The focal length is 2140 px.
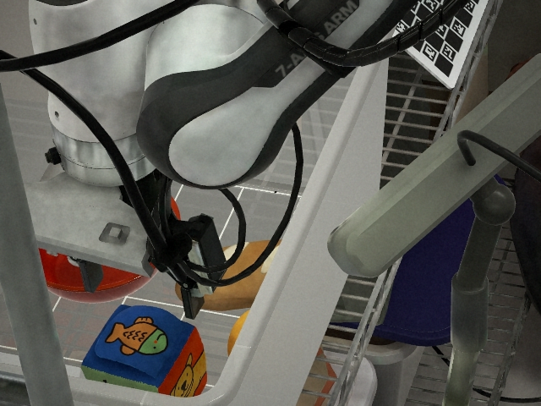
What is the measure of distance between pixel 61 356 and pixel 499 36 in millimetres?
1628

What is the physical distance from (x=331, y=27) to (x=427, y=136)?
3.979 feet

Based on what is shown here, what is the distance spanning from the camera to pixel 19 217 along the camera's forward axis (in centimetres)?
115.3

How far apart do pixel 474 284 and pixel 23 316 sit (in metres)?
0.254

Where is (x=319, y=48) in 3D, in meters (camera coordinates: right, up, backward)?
(0.032, 0.101, -1.402)

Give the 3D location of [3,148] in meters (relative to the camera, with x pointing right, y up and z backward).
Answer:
(-0.139, 0.028, -1.119)

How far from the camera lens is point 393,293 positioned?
2.475m

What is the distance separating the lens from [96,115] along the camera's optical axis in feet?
5.186

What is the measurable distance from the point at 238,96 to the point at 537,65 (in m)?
0.329

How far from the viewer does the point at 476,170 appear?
1.166 m

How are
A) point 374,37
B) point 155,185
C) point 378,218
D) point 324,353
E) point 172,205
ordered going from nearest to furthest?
1. point 378,218
2. point 374,37
3. point 155,185
4. point 172,205
5. point 324,353

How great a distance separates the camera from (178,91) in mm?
1476

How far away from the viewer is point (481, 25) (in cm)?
221.5

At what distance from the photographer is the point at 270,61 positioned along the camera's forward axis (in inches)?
57.26

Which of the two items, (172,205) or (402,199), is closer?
(402,199)

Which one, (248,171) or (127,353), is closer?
(248,171)

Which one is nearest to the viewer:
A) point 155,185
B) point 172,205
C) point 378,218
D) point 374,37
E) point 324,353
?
point 378,218

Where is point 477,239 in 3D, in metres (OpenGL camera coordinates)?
(0.115, -0.020, -1.190)

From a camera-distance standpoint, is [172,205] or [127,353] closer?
[127,353]

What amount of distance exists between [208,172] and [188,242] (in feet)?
0.295

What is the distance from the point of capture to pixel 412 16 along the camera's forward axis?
7.063 feet

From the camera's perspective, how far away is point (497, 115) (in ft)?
3.836

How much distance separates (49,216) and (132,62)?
14.1cm
